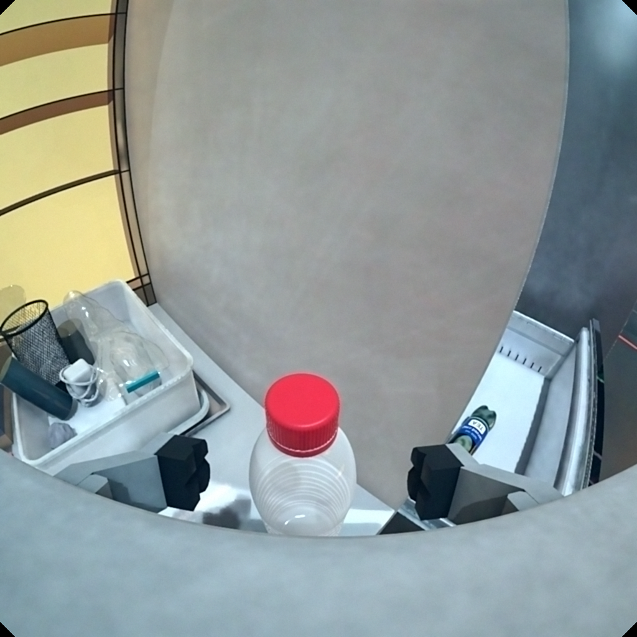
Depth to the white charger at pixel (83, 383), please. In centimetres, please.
about 29.8 cm
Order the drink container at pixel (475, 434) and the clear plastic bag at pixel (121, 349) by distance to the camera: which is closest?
the clear plastic bag
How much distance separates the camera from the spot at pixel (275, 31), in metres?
about 0.135 m
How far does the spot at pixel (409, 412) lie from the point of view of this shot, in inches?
about 7.9 in
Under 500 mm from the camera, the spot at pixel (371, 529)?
yes
